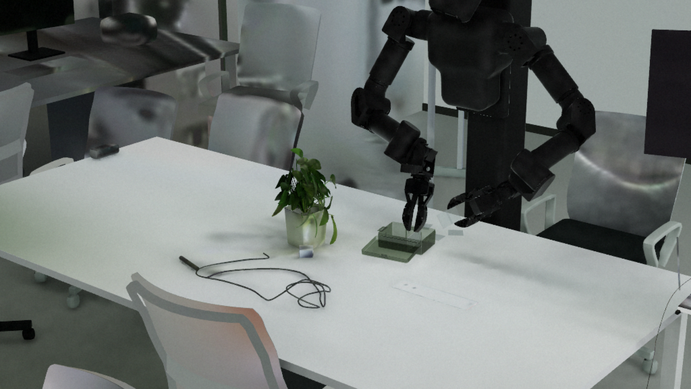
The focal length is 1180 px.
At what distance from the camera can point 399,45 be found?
12.998 feet

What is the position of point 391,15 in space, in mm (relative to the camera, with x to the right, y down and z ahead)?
(152, -597, 3945)

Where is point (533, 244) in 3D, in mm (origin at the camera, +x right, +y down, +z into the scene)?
(613, 162, 3847)

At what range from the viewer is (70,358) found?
4695 mm

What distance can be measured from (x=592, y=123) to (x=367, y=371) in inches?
42.57

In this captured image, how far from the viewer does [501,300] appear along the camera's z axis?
11.294 ft

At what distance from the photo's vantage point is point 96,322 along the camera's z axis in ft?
16.399

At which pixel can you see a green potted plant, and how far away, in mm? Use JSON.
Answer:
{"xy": [304, 217], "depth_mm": 3751}

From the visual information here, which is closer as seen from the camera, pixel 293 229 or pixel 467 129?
pixel 293 229

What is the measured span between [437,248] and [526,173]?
0.491 m

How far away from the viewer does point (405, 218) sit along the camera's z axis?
3.780m

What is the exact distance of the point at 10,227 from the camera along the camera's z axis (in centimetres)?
400.6

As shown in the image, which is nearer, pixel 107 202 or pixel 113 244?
pixel 113 244

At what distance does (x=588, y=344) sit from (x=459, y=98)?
3.484ft

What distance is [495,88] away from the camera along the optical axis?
12.793 ft

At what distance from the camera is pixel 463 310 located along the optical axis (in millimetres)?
3379

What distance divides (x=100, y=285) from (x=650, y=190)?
226.8cm
